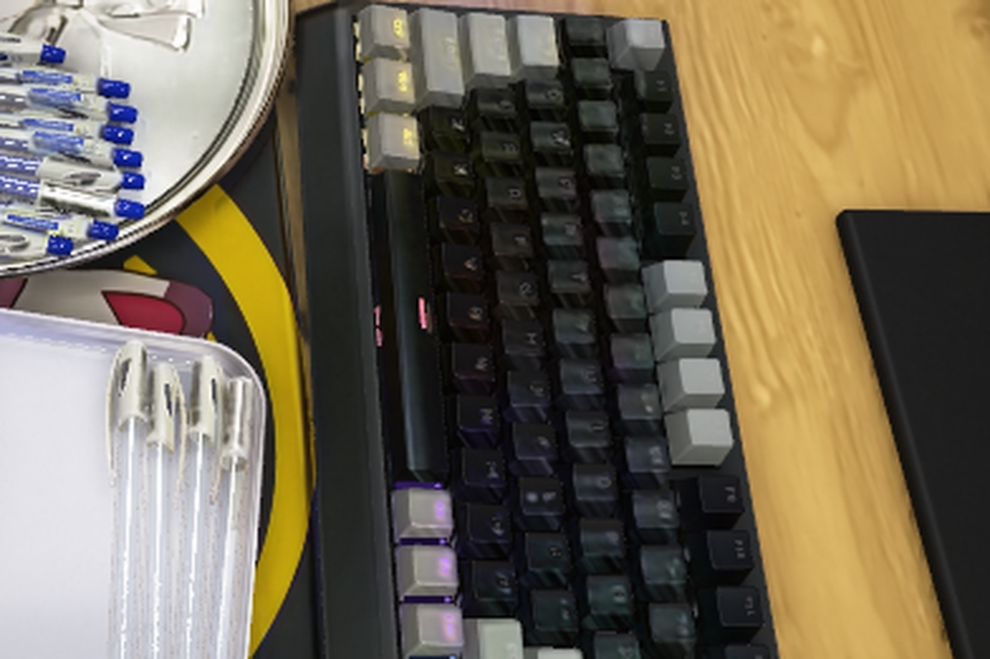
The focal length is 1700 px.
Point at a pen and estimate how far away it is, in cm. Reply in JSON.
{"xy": [92, 208], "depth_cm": 58.1}
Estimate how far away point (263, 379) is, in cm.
58.3
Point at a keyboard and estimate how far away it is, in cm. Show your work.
Position in the image: (539, 491)
Endpoints: (311, 355), (722, 333)
Apparent size = √((722 - 311)² + (355 - 333)²) = 412 px
Physical size ≈ 14.3 cm
Depth = focal length · physical size / apparent size = 1700 · 14.3 / 412 = 59.0 cm
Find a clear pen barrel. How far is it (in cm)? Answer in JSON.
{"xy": [135, 382], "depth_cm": 55.7}
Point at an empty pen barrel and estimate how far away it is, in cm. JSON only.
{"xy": [160, 453], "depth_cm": 54.9}
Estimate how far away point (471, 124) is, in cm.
62.1
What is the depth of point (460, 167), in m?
0.606
